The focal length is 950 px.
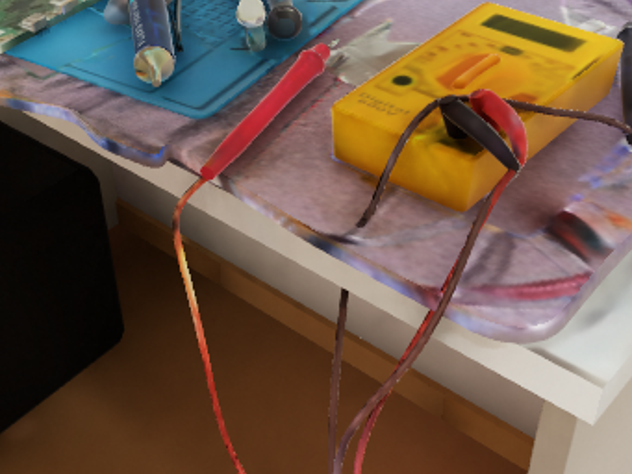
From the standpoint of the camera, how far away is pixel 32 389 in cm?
127.6

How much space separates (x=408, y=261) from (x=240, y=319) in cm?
111.7

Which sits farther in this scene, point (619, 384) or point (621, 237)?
point (621, 237)

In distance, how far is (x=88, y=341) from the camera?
133.2 centimetres

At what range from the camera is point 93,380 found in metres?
1.36

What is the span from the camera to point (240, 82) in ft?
1.50

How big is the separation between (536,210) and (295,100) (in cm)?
12.7

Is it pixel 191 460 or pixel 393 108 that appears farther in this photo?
pixel 191 460

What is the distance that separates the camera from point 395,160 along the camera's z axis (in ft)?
1.21

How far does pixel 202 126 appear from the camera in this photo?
429mm

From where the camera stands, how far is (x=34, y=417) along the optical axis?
1303 mm

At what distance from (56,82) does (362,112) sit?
0.547 feet

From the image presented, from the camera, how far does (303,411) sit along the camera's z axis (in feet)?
4.33

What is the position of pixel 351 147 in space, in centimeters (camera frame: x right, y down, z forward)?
(1.5, -3.8, 39.7)

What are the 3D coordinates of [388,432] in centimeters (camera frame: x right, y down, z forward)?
(9.5, 26.1, 129.4)

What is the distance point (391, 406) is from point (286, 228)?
3.229ft

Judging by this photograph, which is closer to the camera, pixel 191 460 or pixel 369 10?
pixel 369 10
